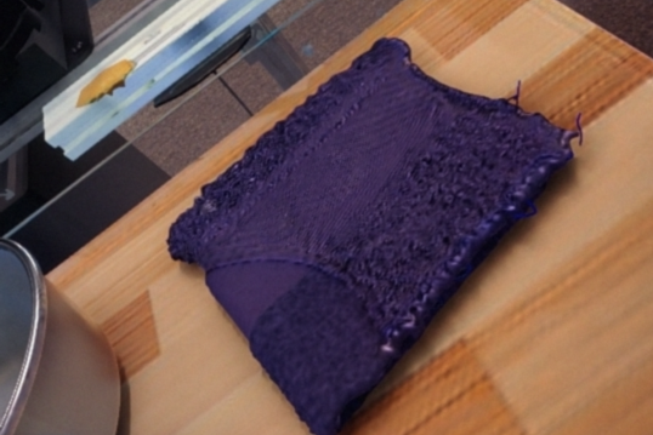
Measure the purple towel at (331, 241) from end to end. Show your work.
Physical span: about 9.6 cm
Endpoints: (246, 338), (465, 92)
Span in pixels = sqrt((465 - 246)^2 + (338 - 92)^2) = 329 px
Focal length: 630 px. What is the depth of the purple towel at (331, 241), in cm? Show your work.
Distance = focal length * physical span / span in pixels = 630 * 9.6 / 329 = 18.4 cm
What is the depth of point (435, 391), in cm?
15.0
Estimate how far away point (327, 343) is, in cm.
15.9
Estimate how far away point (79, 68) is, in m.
0.39
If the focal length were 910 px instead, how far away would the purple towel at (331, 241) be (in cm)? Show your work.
Distance = focal length * physical span / span in pixels = 910 * 9.6 / 329 = 26.6 cm
